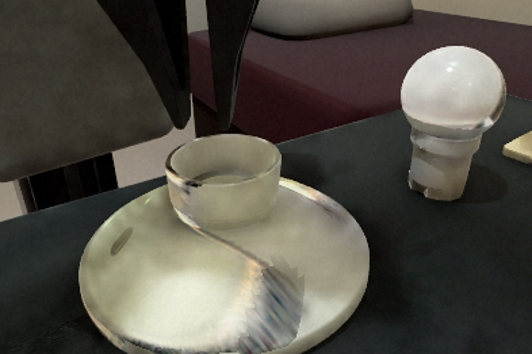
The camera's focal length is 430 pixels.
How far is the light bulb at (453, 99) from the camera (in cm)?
24.8
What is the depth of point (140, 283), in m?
0.181
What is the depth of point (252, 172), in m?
0.225
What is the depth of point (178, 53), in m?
0.174
